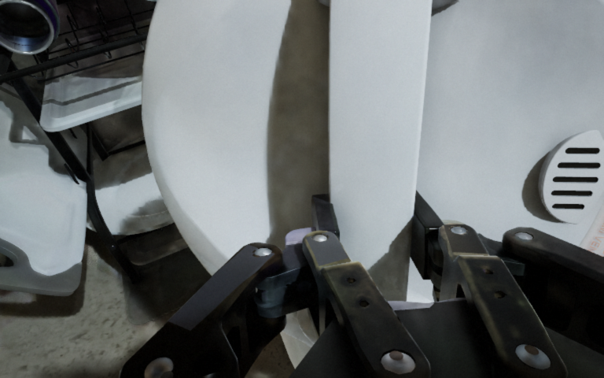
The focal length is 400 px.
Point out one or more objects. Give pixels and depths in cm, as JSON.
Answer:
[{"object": "black dish rack", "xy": [86, 65], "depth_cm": 53.9}]

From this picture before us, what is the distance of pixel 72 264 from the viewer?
1.405ft

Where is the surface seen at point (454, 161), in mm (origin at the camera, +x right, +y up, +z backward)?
(67, 12, -175)

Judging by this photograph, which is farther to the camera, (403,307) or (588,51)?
(588,51)

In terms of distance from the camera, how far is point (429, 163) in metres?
0.18

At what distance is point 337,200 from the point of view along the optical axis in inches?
6.09

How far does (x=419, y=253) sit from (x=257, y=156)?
0.307 ft

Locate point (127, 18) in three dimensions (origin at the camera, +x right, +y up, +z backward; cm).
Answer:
(-27.1, 26.4, -61.9)

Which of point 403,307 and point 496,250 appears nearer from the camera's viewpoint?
point 403,307

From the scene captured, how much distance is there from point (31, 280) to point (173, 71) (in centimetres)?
30.8

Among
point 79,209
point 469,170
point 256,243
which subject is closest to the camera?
point 256,243

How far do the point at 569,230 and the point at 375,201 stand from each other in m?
0.09

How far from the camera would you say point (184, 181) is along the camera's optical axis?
0.22 m

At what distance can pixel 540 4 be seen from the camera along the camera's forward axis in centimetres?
13.7

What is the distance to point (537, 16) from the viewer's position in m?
0.14

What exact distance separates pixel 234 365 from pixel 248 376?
0.44 metres

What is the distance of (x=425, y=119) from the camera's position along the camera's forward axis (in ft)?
0.56

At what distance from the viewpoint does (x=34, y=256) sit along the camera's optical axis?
1.315 feet
